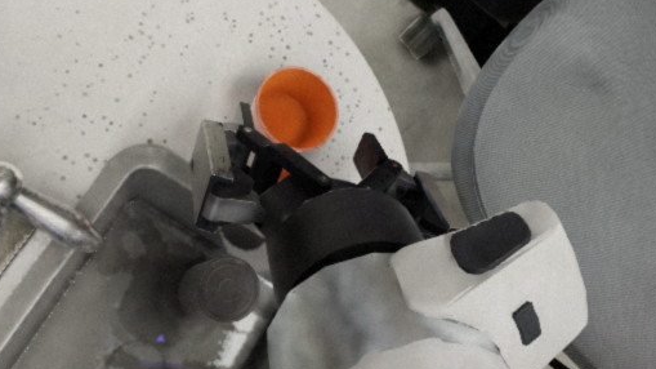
<question>Distance between point column 547, row 352 and the tap lever at column 7, row 187 please
(a) 51.1 centimetres (b) 27.4 centimetres</question>
<answer>(b) 27.4 centimetres</answer>
<question>Distance between point column 312, row 221 and the grey cup at column 201, row 294 please
(a) 17.4 centimetres (b) 8.9 centimetres (c) 33.8 centimetres</question>
<answer>(a) 17.4 centimetres</answer>
<question>Distance between point column 634, row 368 and point column 215, row 221 please
(a) 30.4 centimetres (b) 59.8 centimetres</question>
<answer>(b) 59.8 centimetres</answer>
<question>Distance between point column 596, row 198 and point column 244, row 227 please
(a) 9.7 centimetres (b) 16.2 centimetres (c) 45.6 centimetres (d) 27.2 centimetres</question>
<answer>(c) 45.6 centimetres</answer>
<question>what depth is the grey cup at column 201, row 294 at
(a) 81.5 centimetres (b) 43.1 centimetres (c) 12.1 centimetres (d) 22.8 centimetres</question>
<answer>(b) 43.1 centimetres</answer>
<question>Is the tap lever at column 7, row 187 in excess of 69 centimetres from the lens?
(a) No (b) Yes</question>
<answer>(a) No</answer>
<question>In terms of distance from the camera, does point column 547, row 352 exceed point column 638, row 181?
(a) No (b) Yes</question>
<answer>(a) No</answer>
